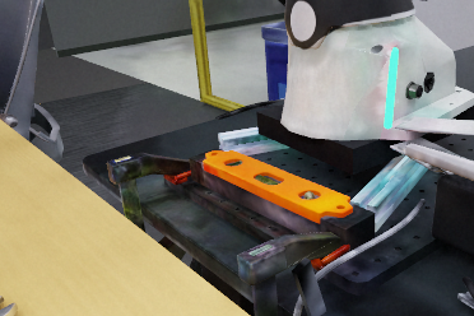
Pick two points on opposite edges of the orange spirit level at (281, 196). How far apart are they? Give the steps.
Physical size ≈ 4.8 cm
Opposite edges: (272, 220), (291, 173)
Size in pixels = √((291 - 272)² + (220 - 173)²) = 51 px
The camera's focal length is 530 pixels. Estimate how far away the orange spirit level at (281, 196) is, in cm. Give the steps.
Distance = focal length · physical size / size in pixels = 530 · 4.8 / 51 = 49.9 cm
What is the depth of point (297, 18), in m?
0.498
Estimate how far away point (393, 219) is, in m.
0.480
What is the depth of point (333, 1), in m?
0.471
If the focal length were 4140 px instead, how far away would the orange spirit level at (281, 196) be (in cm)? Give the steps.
Distance = focal length · physical size / size in pixels = 4140 · 4.8 / 51 = 389.6 cm
